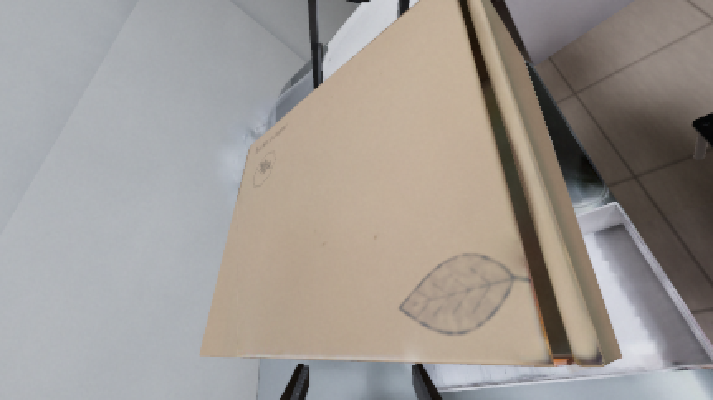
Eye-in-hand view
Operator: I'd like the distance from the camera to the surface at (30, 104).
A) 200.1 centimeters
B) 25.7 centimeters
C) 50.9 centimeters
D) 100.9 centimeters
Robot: C) 50.9 centimeters
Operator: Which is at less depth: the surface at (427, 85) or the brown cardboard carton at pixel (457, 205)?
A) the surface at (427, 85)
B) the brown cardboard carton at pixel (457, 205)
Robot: B) the brown cardboard carton at pixel (457, 205)
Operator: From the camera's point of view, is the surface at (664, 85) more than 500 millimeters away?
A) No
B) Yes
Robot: B) Yes
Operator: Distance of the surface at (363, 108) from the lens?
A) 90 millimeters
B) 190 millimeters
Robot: B) 190 millimeters
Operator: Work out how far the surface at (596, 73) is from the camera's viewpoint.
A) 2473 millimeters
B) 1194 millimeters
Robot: B) 1194 millimeters
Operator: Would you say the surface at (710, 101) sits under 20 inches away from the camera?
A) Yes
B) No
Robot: B) No
